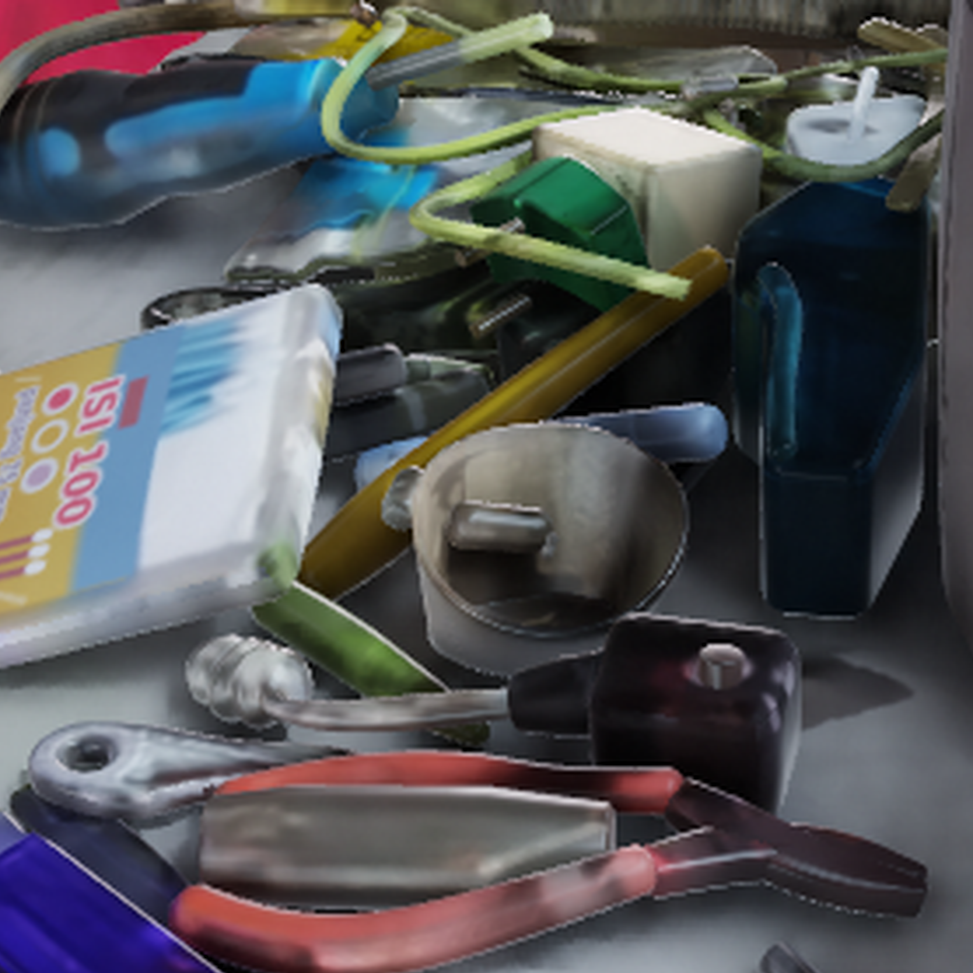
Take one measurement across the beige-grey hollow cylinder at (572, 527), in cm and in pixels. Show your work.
True span ≈ 5.1 cm
Opposite edges: (420, 587), (678, 486)
Span in the image = sqrt((678 - 420)^2 + (587 - 486)^2) = 277 px
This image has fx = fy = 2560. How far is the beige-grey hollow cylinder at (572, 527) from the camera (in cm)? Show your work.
Depth = focal length * true span / span in the image = 2560 * 5.1 / 277 = 47.1 cm
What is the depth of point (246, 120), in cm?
58.2
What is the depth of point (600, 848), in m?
0.414
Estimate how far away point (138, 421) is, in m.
0.496
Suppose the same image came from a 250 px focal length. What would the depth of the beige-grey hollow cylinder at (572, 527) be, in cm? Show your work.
Depth = focal length * true span / span in the image = 250 * 5.1 / 277 = 4.6 cm
